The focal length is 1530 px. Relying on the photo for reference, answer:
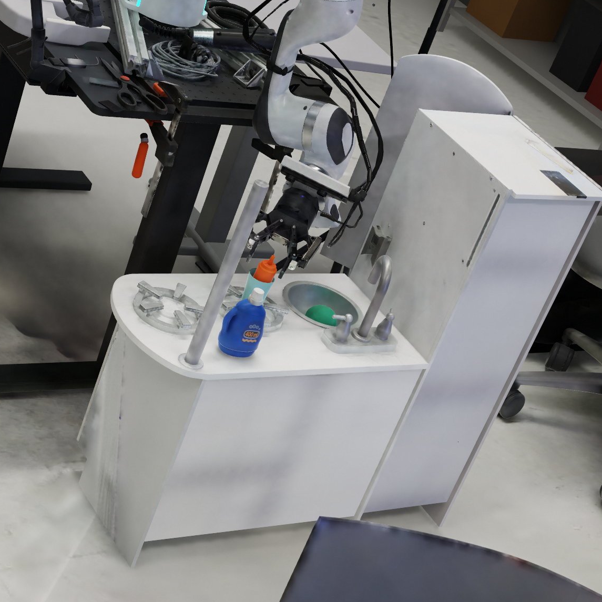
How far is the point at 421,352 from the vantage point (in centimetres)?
288.3

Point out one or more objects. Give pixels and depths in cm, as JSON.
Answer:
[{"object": "coiled grey cable", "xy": [166, 67], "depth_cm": 290.8}, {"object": "gray faucet spout", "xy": [380, 268], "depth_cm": 283.8}, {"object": "blue detergent bottle", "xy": [242, 316], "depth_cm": 260.5}]

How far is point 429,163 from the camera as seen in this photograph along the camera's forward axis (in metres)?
2.854

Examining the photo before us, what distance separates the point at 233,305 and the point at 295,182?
10.07 inches

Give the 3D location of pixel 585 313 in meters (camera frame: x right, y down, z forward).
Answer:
(0.752, 0.032, 4.046)

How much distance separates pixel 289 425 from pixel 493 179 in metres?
0.575

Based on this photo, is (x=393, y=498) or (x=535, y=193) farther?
(x=393, y=498)

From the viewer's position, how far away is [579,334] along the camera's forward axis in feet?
13.096

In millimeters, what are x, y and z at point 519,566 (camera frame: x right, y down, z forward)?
(257, 312, 1794)

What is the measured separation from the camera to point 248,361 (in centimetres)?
264.7

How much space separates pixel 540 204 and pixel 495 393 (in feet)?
1.507

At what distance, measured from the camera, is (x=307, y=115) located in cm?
278.5

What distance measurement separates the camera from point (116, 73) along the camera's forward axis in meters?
2.843

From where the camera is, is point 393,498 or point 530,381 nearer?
point 393,498

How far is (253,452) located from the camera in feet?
9.080

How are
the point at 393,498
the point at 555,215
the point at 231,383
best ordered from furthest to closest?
the point at 393,498
the point at 555,215
the point at 231,383

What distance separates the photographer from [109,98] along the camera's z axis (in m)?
2.752

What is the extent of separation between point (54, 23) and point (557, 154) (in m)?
0.984
